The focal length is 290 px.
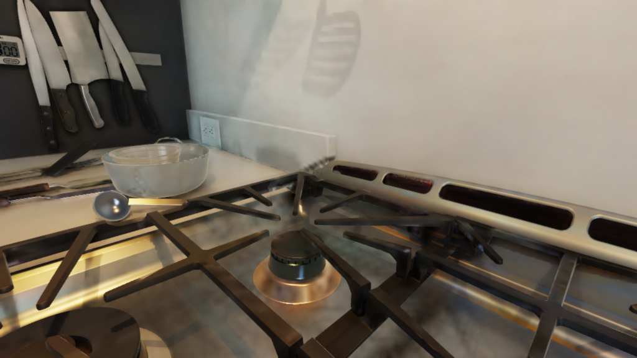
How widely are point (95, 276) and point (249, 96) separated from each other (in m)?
0.56

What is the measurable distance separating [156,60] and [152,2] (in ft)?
0.54

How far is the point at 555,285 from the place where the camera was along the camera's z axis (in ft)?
0.78

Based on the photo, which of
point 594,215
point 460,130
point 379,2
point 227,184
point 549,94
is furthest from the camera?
point 227,184

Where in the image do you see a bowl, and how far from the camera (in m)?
(162, 185), 0.487 m

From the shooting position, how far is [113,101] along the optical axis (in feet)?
2.85

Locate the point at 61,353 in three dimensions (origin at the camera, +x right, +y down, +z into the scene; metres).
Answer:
(-0.149, 0.101, 0.171)

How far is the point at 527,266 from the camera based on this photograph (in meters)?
0.32

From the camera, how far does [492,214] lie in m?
0.34

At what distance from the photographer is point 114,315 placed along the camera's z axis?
0.24m

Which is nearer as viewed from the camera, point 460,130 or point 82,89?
point 460,130

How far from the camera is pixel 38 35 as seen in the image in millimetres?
721

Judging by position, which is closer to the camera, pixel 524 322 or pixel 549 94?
pixel 524 322

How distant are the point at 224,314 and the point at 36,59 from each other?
85.4 centimetres

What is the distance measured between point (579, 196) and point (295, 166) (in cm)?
47.0

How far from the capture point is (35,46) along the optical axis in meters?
0.72

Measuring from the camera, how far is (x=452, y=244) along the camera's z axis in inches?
13.83

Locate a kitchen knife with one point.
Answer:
[34,65]

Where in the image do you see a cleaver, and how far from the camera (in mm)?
(85,73), 797 mm

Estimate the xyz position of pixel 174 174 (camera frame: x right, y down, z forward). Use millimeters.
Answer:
(-239, -8, 490)
